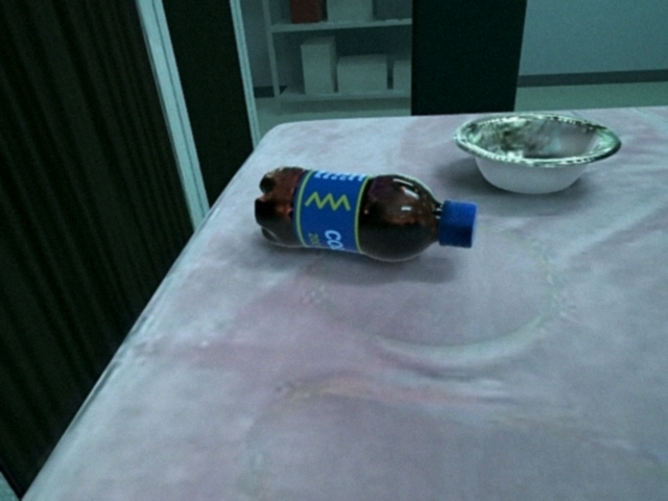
**Question:** From the camera, how far is the surface at column 504, row 308? [cm] Reply in plain English.
**Answer:** Close to 28.9 centimetres.

**Question:** From the camera, how far is the silver metal bowl seen at column 509, row 149? [cm] Reply in plain English.
**Answer:** Close to 46.9 centimetres.

**Question:** From the camera, how far is the cola bottle seen at column 396, row 212? [cm] Reply in plain English.
**Answer:** Close to 30.3 centimetres.

**Question:** From the camera, how far is the surface at column 117, row 241? [cm] Reply in plain English.
**Answer:** Close to 78.4 centimetres.

**Question:** From the camera, how far is the surface at column 510, row 460? [cm] Reply in plain English.
**Answer:** Close to 20.5 centimetres.

